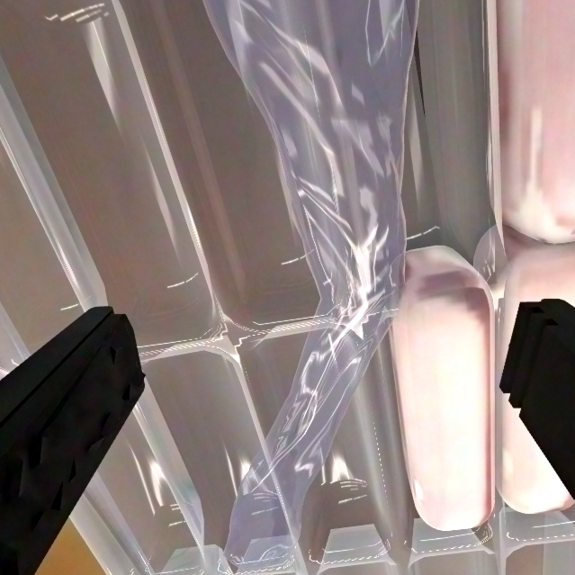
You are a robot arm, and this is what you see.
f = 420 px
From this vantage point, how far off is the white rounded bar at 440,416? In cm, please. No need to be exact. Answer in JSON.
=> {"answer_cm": 14}
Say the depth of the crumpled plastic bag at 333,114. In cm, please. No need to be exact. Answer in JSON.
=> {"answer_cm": 10}
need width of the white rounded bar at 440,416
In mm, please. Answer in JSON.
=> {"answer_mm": 33}
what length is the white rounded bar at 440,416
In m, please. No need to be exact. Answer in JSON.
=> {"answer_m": 0.10}
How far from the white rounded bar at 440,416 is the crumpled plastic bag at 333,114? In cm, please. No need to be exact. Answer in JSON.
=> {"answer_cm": 9}
